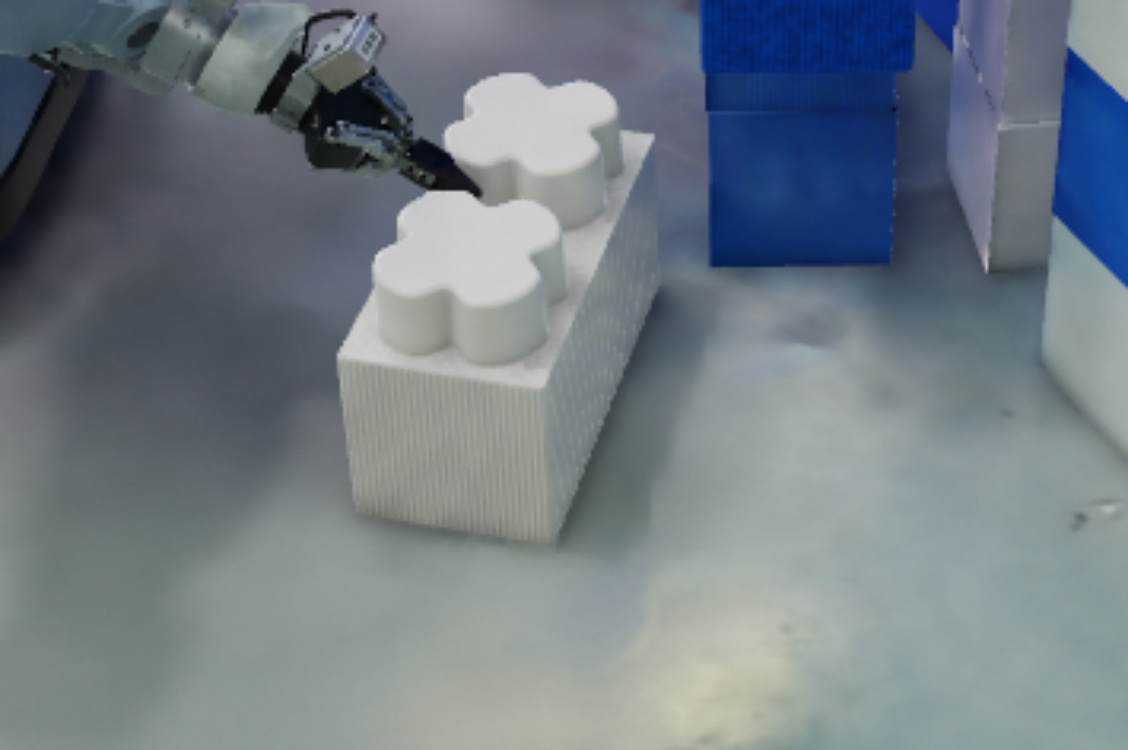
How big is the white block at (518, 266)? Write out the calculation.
True size ≈ 34.9 cm
Opposite edges: (415, 524), (593, 82)
Size in pixels = √((593 - 415)² + (524 - 82)²) = 476 px
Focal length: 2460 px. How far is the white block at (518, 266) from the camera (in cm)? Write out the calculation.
Distance = focal length × true size / size in pixels = 2460 × 34.9 / 476 = 180.4 cm
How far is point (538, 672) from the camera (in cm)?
166.2
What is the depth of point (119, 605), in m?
1.699
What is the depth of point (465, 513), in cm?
175.3
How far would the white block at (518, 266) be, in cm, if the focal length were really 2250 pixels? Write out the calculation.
Distance = focal length × true size / size in pixels = 2250 × 34.9 / 476 = 165.0 cm
